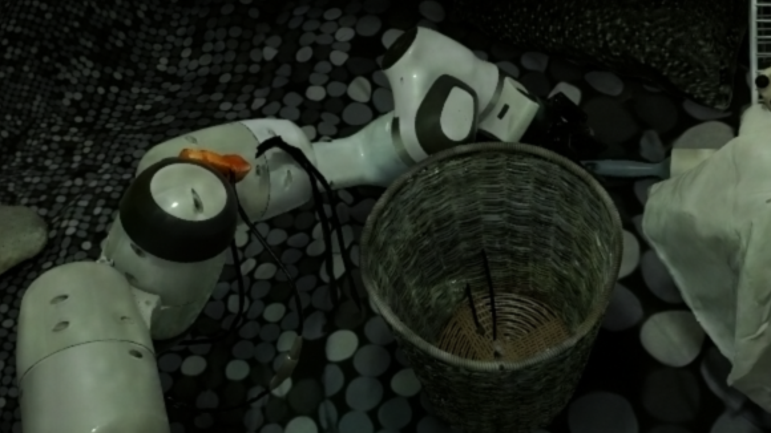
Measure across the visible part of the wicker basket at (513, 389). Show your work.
Actual size ≈ 26.8 cm
Edges: (397, 342), (619, 216)
Size in the image = √((619 - 397)² + (342 - 216)²) = 255 px
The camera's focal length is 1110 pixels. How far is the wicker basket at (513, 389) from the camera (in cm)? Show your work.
Distance from the camera = focal length · actual size / size in the image = 1110 · 26.8 / 255 = 116.7 cm
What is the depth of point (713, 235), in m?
1.153
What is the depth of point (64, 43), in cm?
174.0
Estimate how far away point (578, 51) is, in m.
1.691
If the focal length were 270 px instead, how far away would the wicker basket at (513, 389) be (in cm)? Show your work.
Distance from the camera = focal length · actual size / size in the image = 270 · 26.8 / 255 = 28.4 cm
